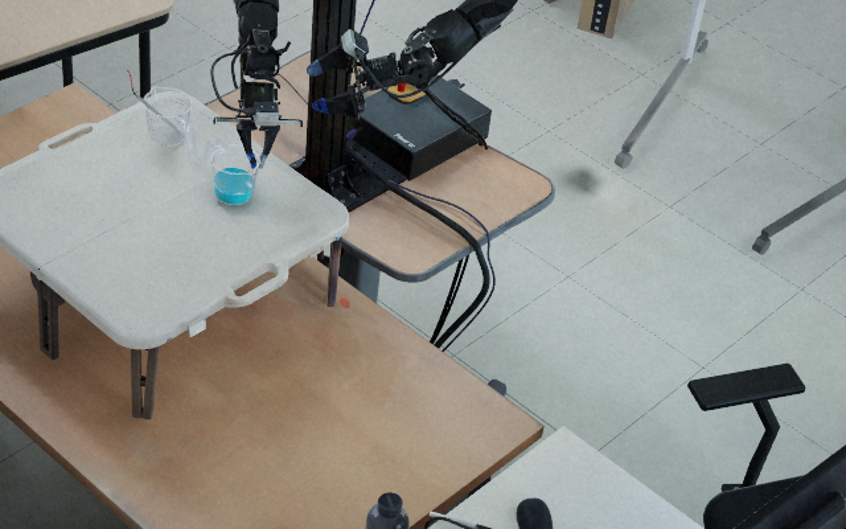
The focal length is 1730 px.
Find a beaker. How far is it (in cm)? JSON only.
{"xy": [241, 179], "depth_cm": 320.9}
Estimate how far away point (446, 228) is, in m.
3.598
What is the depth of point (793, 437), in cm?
429.6
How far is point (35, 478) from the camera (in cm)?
397.0
